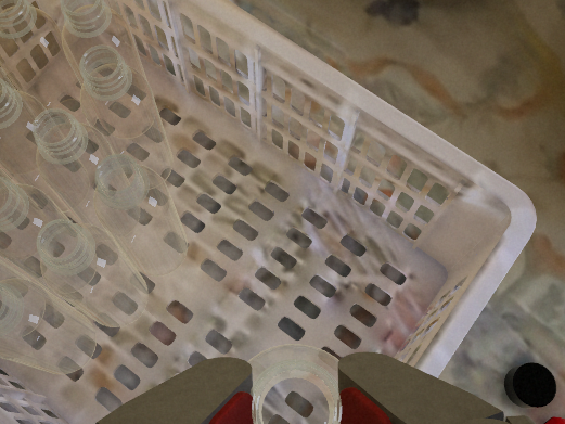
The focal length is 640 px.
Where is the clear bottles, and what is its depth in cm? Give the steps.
Pixel: (7, 333)
Opposite edges: (16, 361), (39, 285)
Apparent size = √((39 − 16)² + (361 − 285)²) = 79 px
Actual size ≈ 5.2 cm
Distance from the camera = focal length × actual size / apparent size = 640 × 5.2 / 79 = 42.1 cm
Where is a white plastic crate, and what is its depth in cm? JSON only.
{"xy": [465, 226], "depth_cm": 47.1}
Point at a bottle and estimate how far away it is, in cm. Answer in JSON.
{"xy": [128, 195], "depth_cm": 40.5}
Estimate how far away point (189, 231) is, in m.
0.568
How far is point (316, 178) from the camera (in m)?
0.583
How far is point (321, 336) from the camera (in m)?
0.539
